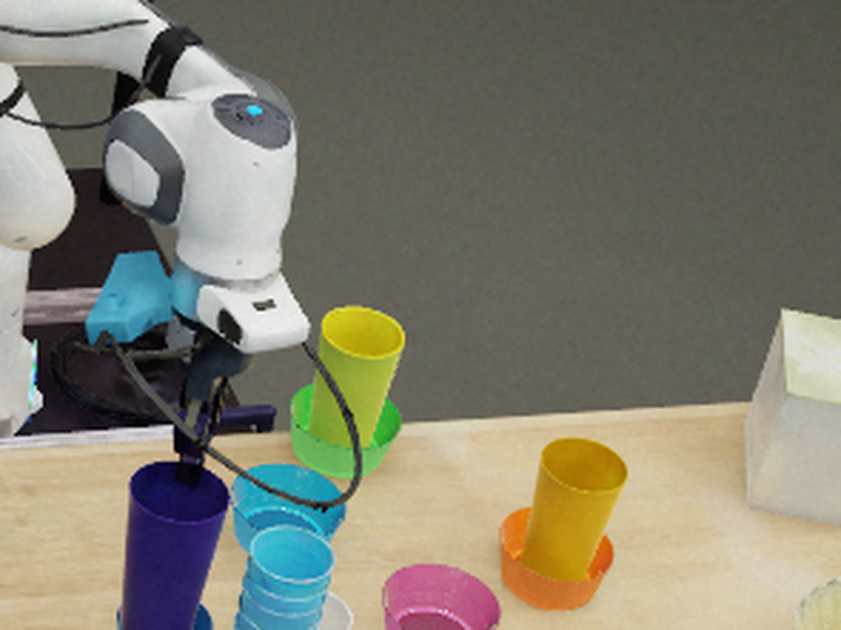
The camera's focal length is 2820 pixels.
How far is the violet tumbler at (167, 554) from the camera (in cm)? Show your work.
True size ≈ 7.6 cm
Edge pixels: (125, 551), (213, 558)
Size in pixels = sqrt((213 - 125)^2 + (558 - 551)^2) = 88 px
Depth = focal length * true size / size in pixels = 2820 * 7.6 / 88 = 243.5 cm
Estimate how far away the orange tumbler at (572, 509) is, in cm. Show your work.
True size ≈ 7.8 cm
Edge pixels: (531, 501), (609, 517)
Size in pixels = sqrt((609 - 531)^2 + (517 - 501)^2) = 80 px
Depth = focal length * true size / size in pixels = 2820 * 7.8 / 80 = 274.9 cm
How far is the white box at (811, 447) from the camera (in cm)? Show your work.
True size ≈ 22.0 cm
Edge pixels: (797, 518), (837, 319)
Size in pixels = sqrt((837 - 797)^2 + (518 - 319)^2) = 203 px
Depth = focal length * true size / size in pixels = 2820 * 22.0 / 203 = 305.6 cm
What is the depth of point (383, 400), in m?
2.943
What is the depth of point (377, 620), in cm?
280.9
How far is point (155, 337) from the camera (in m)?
3.254
